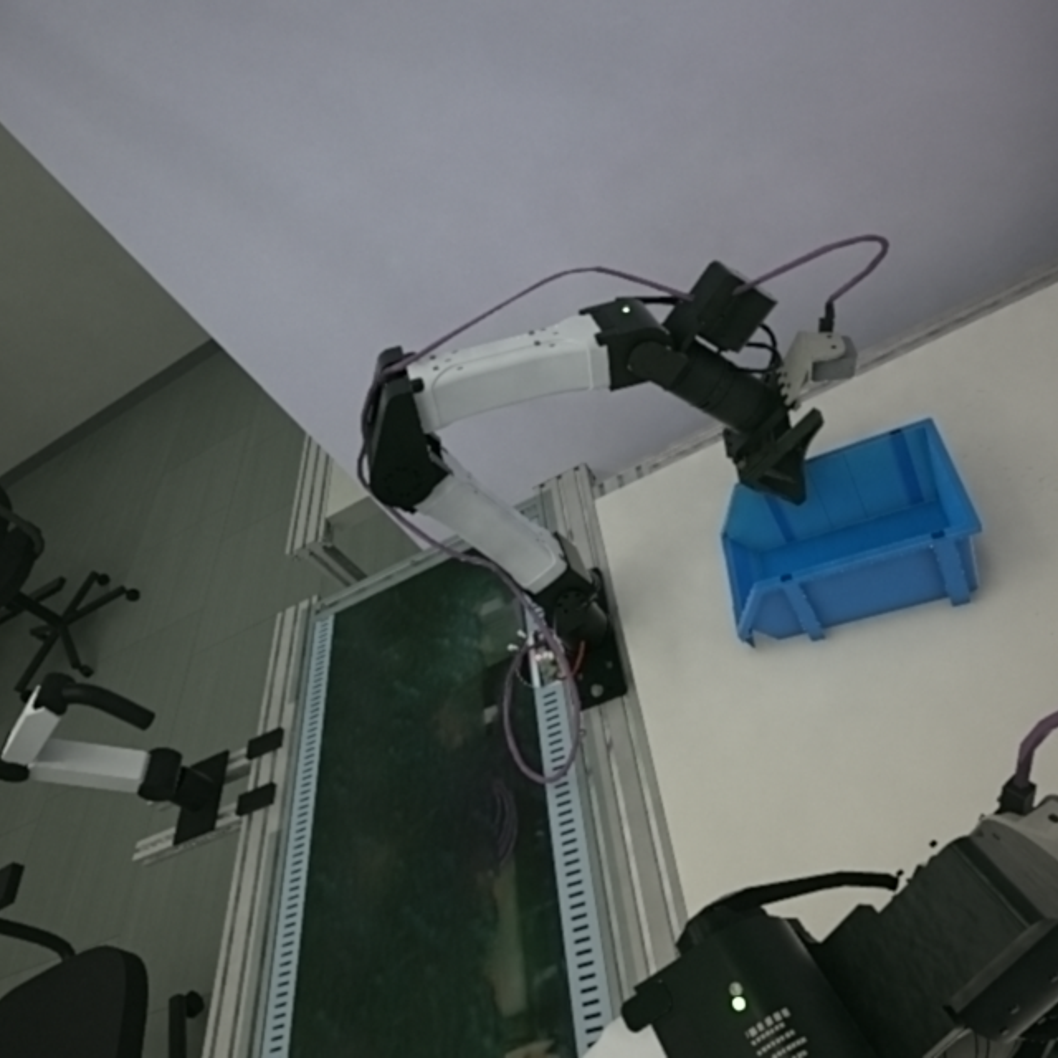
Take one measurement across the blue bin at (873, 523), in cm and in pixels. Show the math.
Physical size ≈ 25.8 cm
Opposite edges: (726, 565), (971, 505)
Size in pixels = sqrt((971 - 726)^2 + (565 - 505)^2) = 252 px
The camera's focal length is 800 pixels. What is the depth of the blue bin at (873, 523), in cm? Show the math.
Depth = focal length * physical size / size in pixels = 800 * 25.8 / 252 = 81.9 cm
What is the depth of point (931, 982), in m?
0.294
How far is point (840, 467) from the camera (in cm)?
84.7
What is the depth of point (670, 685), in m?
0.904
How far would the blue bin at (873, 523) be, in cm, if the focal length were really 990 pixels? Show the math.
Depth = focal length * physical size / size in pixels = 990 * 25.8 / 252 = 101.4 cm
